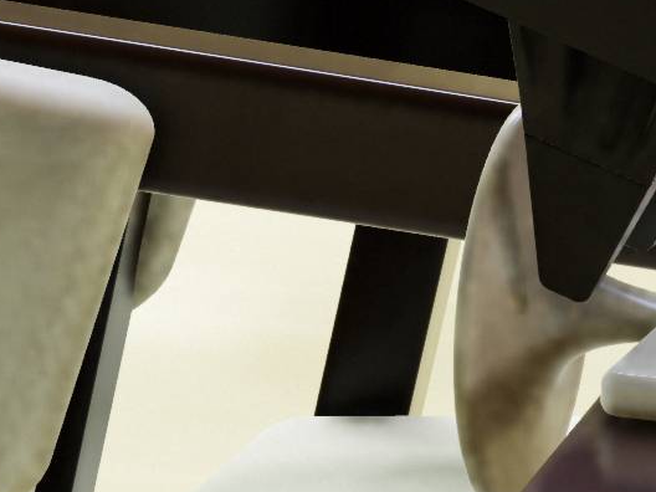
Query: Is it the case that the surface at x=423, y=312 is closer to the camera than the surface at x=485, y=22? Write 1 for yes and 0 for no.
Result: 0
Query: Give me the range from the camera to the surface at x=65, y=321. I need it in feet.
Result: 5.7 ft
Query: Distance of the surface at x=440, y=441 relative to the surface at x=485, y=22, in feet?
Result: 2.0 ft
